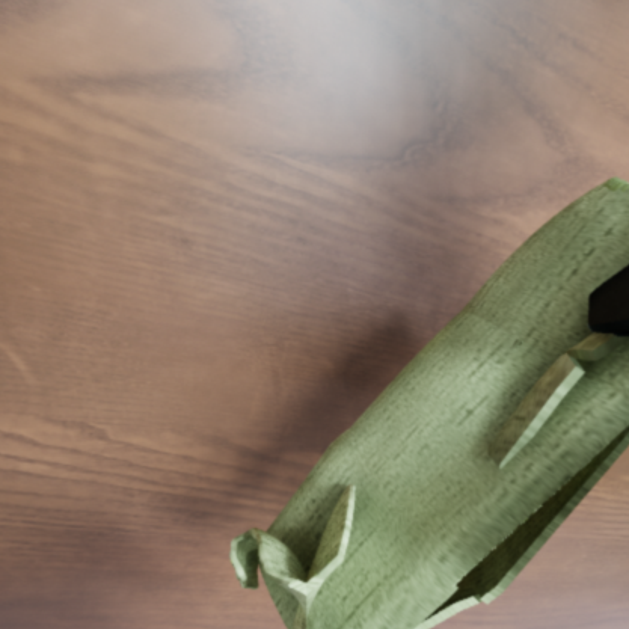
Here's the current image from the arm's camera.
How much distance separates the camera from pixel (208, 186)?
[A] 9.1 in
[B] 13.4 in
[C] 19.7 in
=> A
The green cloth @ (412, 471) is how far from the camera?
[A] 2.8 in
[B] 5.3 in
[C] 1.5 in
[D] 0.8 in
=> B
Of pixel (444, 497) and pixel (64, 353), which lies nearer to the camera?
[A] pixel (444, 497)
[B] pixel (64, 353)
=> A
